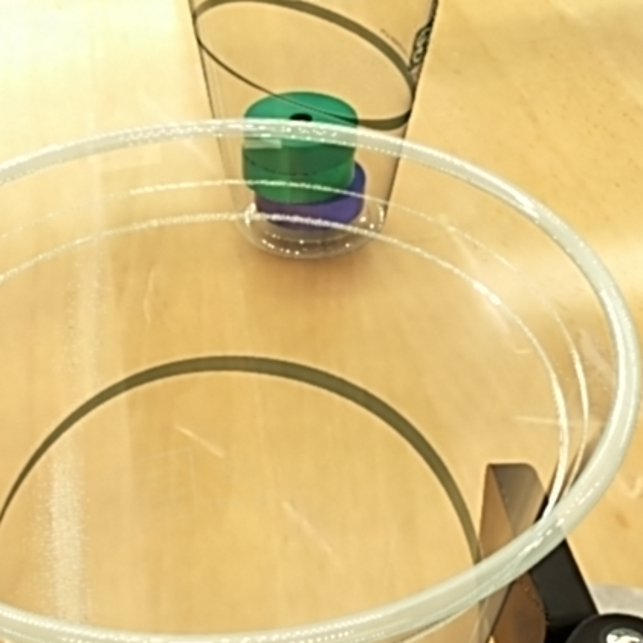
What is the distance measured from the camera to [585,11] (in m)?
0.551

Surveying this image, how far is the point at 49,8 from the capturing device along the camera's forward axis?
21.63 inches

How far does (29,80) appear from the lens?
0.492 m

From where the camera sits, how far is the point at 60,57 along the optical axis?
0.509 meters

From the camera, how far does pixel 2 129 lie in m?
0.459
